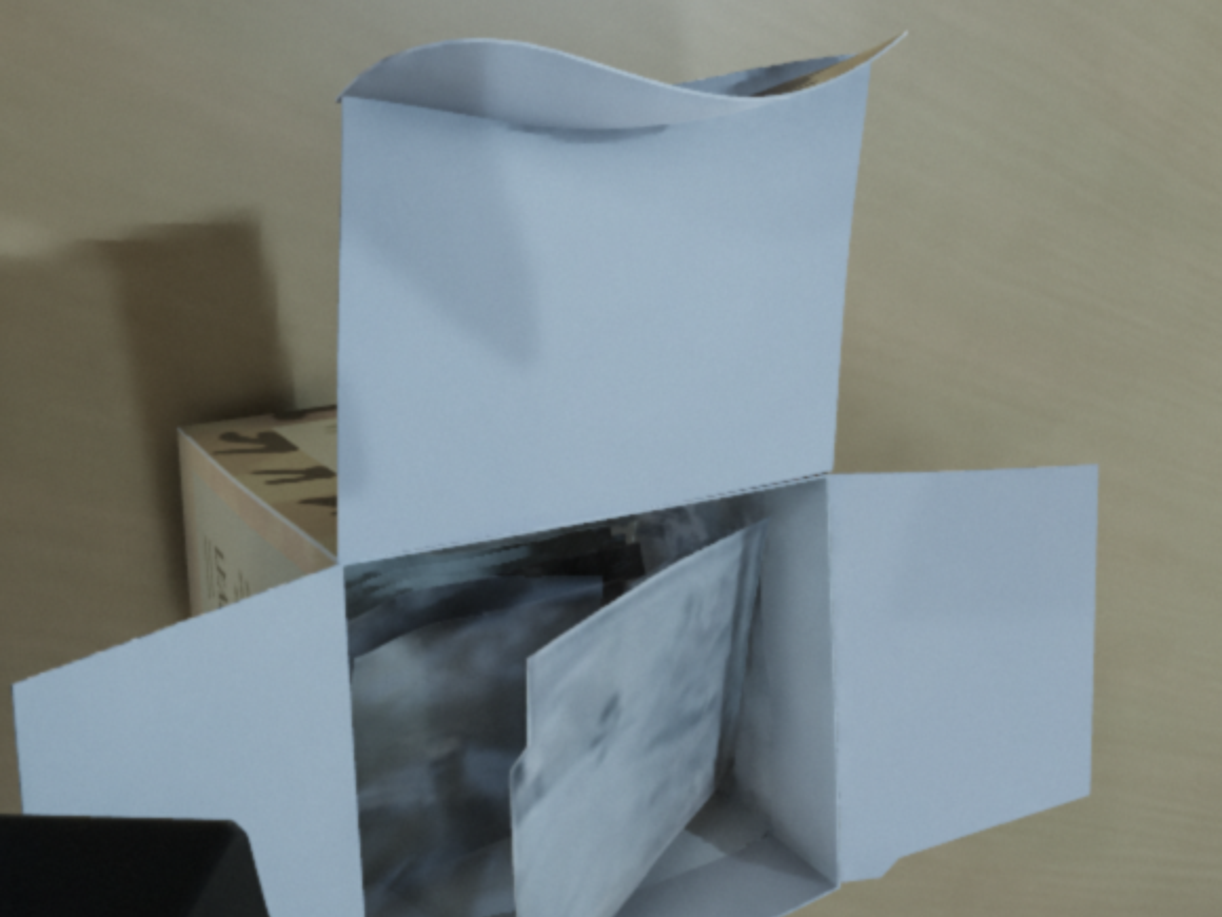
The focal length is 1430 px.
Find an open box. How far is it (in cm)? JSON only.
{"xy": [698, 275], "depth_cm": 20.6}
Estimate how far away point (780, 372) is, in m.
0.22
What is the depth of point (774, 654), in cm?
24.5
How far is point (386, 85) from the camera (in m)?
0.17
